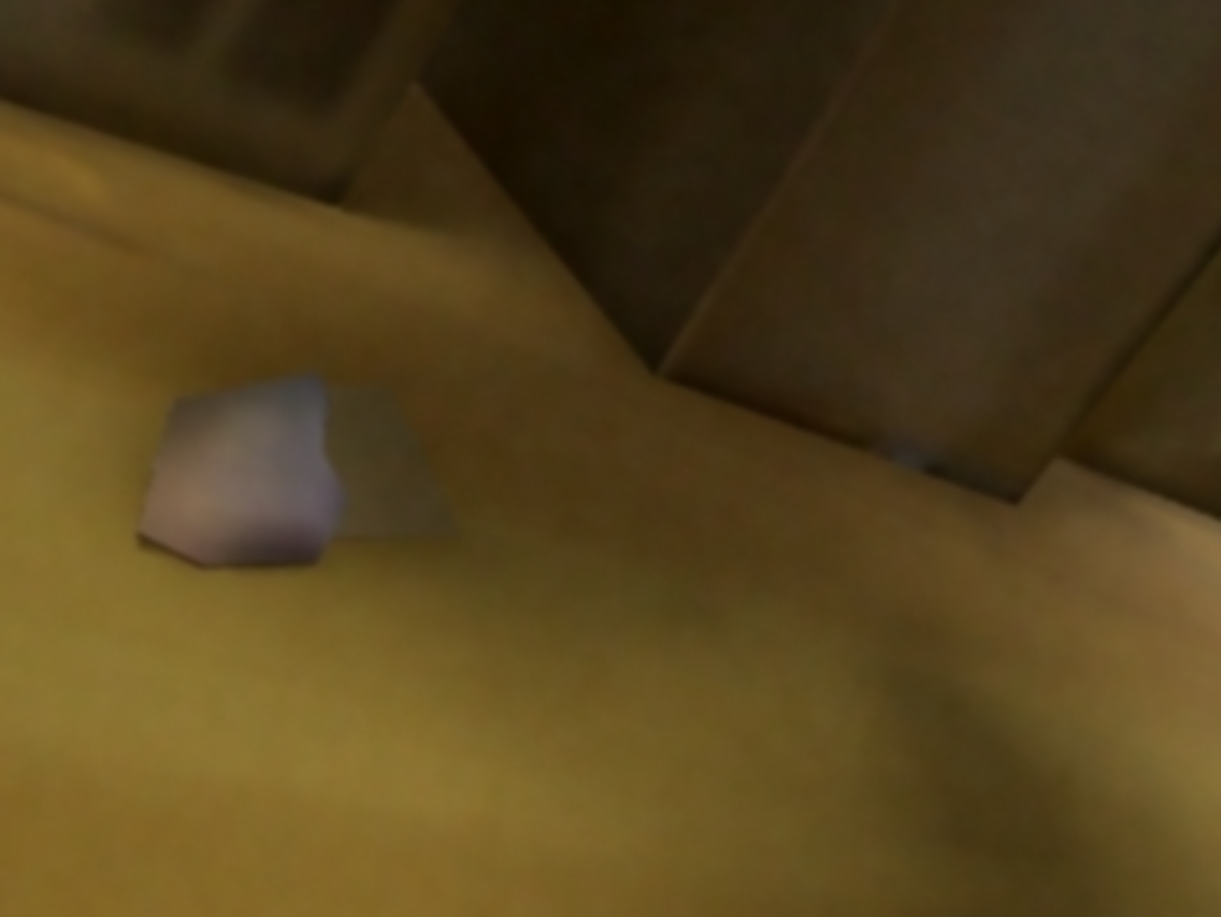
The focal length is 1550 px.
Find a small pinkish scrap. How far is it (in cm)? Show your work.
Location: (335, 463)
Endpoints: (271, 380), (305, 566)
Size in the image = sqrt((305 - 271)**2 + (566 - 380)**2) = 189 px
Actual size ~ 1.7 cm
Depth = focal length * actual size / size in the image = 1550 * 1.7 / 189 = 13.9 cm
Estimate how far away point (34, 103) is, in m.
0.184
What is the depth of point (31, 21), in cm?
17.8
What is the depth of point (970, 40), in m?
0.237
